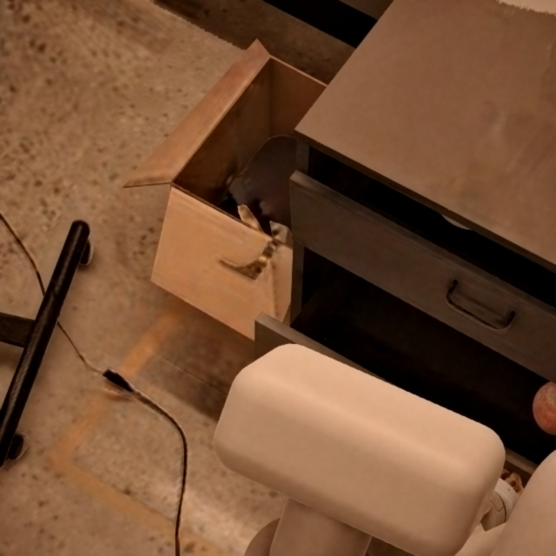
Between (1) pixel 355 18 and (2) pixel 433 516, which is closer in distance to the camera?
(2) pixel 433 516

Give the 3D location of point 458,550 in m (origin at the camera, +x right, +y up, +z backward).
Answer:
(0.147, -0.222, -1.424)

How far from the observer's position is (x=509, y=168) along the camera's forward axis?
7.310 ft

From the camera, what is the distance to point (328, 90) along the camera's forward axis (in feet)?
7.513

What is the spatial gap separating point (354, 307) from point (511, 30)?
54.4cm

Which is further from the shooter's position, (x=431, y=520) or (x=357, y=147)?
(x=357, y=147)

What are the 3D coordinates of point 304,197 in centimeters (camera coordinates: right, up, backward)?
(3.6, 10.9, -237.0)

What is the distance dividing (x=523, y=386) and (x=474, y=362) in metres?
0.081

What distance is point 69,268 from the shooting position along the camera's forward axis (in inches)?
119.67

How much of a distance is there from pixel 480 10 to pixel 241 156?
785 mm

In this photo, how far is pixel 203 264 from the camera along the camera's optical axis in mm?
2849

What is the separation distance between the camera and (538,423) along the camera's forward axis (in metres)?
2.550

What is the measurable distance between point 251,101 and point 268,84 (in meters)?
0.056

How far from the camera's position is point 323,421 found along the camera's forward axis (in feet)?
4.669

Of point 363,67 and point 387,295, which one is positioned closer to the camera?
point 363,67

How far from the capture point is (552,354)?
2.306 metres

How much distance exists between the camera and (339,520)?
57.04 inches
